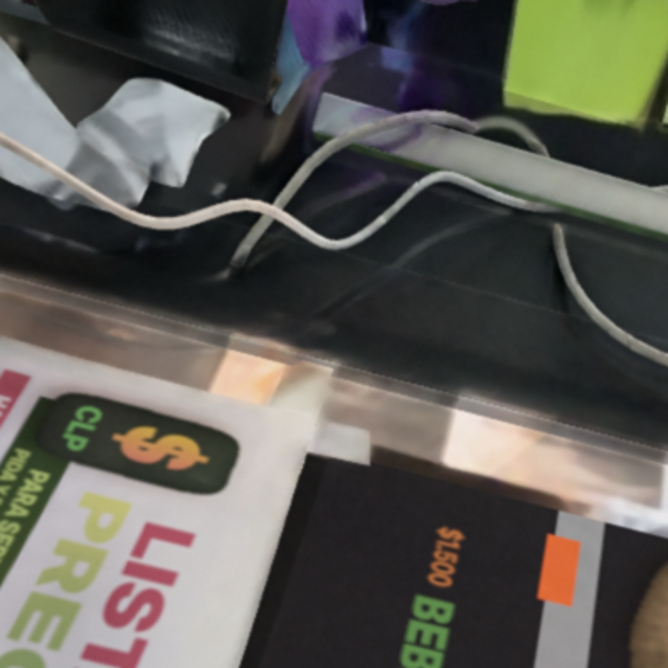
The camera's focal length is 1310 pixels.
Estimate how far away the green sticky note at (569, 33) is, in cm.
60.5
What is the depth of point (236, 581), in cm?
48.5
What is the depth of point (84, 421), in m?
0.522
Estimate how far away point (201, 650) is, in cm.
46.2
